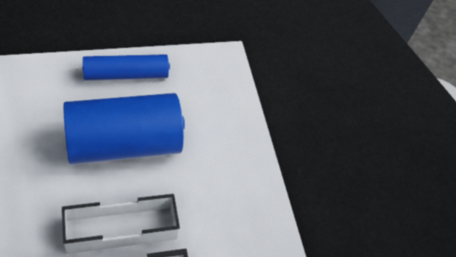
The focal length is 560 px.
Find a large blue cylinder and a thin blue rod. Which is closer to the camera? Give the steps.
Large blue cylinder: pixel (112, 127), depth ≈ 27.6 cm
Thin blue rod: pixel (109, 63), depth ≈ 32.0 cm
Comparison: 27.6 < 32.0
Answer: large blue cylinder
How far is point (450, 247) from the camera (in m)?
0.301
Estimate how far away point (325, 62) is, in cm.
36.9
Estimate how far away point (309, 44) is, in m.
0.377
